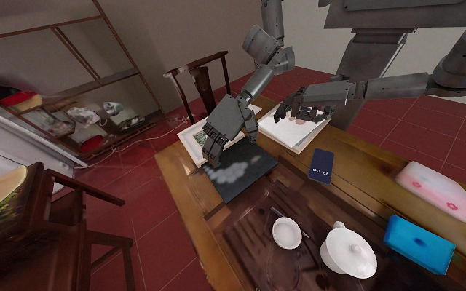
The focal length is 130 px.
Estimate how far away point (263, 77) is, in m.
0.368
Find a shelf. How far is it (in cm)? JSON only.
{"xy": [81, 89], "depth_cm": 142.8}
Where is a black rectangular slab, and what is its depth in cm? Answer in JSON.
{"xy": [241, 164], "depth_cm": 55.0}
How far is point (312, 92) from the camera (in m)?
0.388
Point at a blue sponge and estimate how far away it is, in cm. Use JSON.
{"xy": [402, 230], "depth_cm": 34.7}
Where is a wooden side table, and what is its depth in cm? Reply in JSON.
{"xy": [36, 204], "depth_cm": 68.0}
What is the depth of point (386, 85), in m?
0.305
